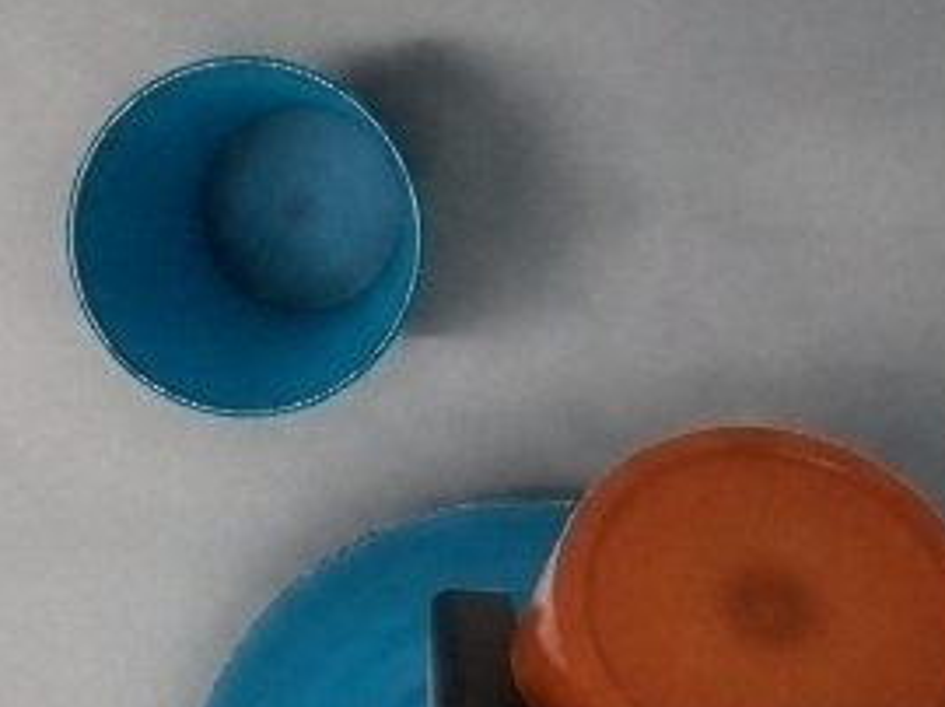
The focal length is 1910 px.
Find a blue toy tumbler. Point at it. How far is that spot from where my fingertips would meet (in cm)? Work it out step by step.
Where the fingertips would meet: pixel (683, 698), depth: about 16.8 cm
Blue toy tumbler: pixel (173, 239), depth: about 25.5 cm
Forward = object depth - fingertip depth = 25.5 - 16.8 = 8.7 cm
Right of the fingertips: about -4.7 cm
Down from the fingertips: about -4.7 cm
Distance = sqrt(forward^2 + right^2 + down^2) = sqrt(8.7^2 + (-4.7)^2 + (-4.7)^2) = 10.9 cm
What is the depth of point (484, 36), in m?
0.26
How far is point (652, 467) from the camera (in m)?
0.14
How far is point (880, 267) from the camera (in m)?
0.26
